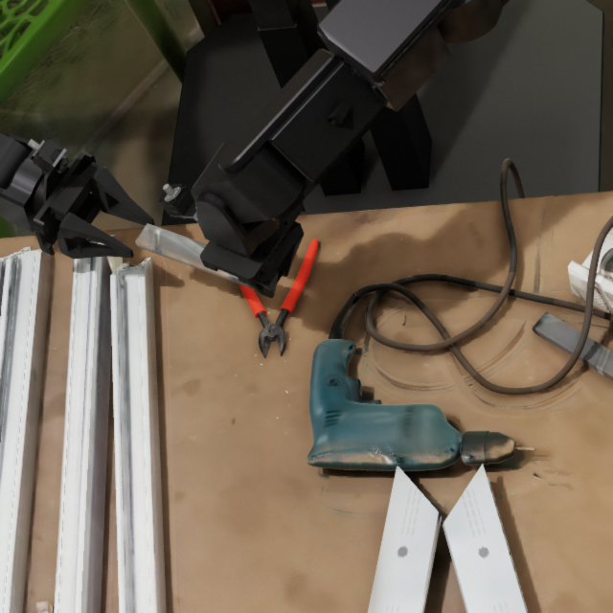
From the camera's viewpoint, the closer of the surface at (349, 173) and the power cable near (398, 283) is the power cable near (398, 283).
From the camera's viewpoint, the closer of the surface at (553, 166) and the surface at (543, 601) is the surface at (543, 601).
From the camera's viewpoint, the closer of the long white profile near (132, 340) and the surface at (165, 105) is the long white profile near (132, 340).
